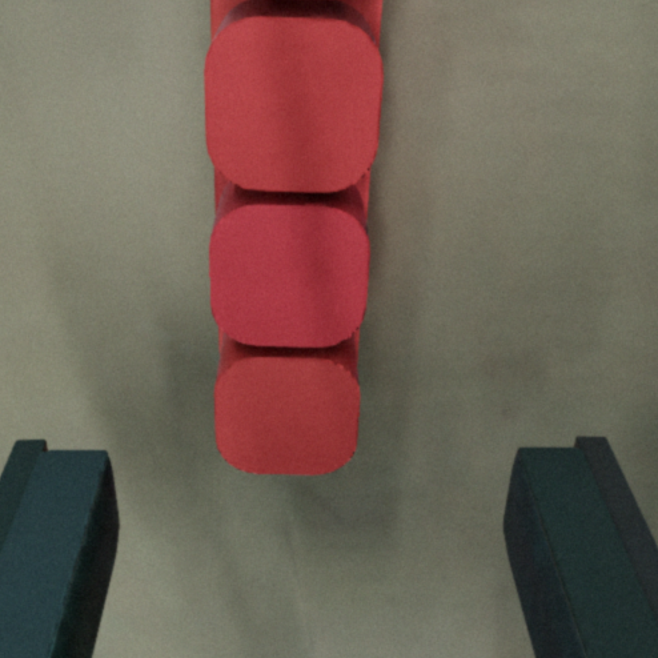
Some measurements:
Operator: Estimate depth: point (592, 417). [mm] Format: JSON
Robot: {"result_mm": 245}
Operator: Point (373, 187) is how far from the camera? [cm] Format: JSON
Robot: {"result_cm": 20.7}
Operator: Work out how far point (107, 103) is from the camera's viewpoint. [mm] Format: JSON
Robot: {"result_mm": 194}
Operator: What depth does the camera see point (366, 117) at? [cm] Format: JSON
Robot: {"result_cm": 13.8}
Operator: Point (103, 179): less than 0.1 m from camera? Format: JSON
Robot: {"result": false}
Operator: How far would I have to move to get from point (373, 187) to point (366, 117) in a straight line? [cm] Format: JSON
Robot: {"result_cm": 6.9}
